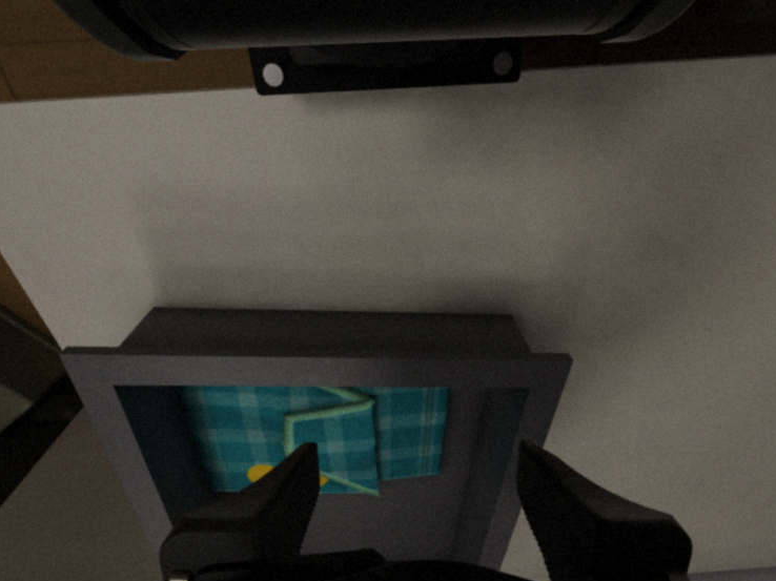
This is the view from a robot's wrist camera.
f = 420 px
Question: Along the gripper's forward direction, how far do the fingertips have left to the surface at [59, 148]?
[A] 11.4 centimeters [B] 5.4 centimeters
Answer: A

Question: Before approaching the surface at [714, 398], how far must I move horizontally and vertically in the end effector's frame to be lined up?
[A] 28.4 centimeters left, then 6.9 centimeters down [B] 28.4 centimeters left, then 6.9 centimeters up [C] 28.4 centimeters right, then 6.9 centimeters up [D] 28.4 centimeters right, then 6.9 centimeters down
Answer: D

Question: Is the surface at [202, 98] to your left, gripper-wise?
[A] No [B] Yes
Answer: B

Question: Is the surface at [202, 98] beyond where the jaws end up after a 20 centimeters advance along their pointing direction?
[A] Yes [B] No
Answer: B

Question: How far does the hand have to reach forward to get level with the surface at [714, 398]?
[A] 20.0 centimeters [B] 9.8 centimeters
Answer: A

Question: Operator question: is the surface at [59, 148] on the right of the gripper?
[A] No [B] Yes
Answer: A

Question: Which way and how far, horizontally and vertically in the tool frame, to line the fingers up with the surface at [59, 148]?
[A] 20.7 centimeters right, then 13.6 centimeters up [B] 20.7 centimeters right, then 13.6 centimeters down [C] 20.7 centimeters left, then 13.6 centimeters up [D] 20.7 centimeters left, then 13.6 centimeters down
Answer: C

